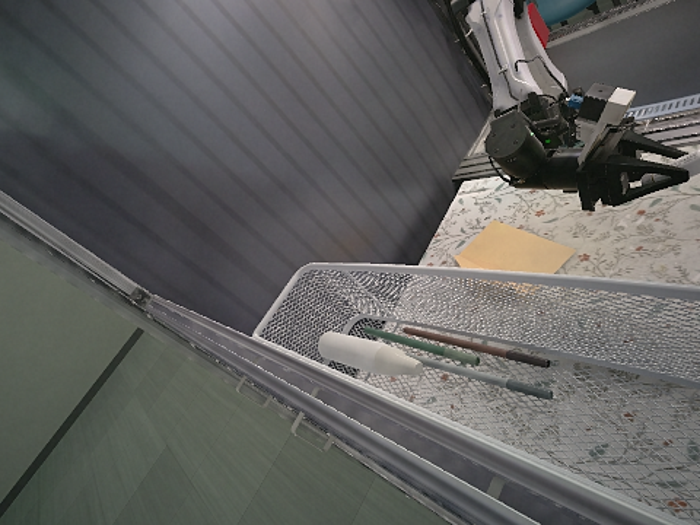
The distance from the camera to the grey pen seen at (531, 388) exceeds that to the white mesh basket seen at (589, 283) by 79 mm.
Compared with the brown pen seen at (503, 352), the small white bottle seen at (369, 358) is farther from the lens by 56 mm.
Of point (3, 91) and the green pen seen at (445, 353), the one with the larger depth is point (3, 91).
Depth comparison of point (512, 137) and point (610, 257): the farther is point (610, 257).
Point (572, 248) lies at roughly 801 mm from the camera.
